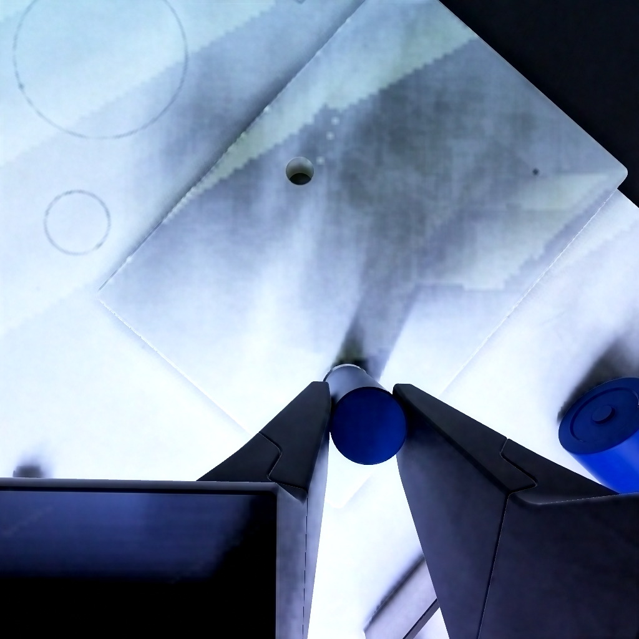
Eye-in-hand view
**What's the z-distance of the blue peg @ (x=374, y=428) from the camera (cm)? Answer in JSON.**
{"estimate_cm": 9}

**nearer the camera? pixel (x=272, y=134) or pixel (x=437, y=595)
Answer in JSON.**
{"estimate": "pixel (x=437, y=595)"}

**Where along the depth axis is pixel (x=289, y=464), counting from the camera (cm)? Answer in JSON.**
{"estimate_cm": 6}

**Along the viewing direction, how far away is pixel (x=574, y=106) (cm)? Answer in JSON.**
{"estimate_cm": 17}

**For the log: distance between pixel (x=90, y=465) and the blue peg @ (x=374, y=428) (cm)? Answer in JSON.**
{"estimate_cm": 11}

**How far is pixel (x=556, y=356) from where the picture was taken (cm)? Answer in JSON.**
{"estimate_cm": 16}

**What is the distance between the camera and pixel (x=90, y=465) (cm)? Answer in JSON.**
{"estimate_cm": 15}

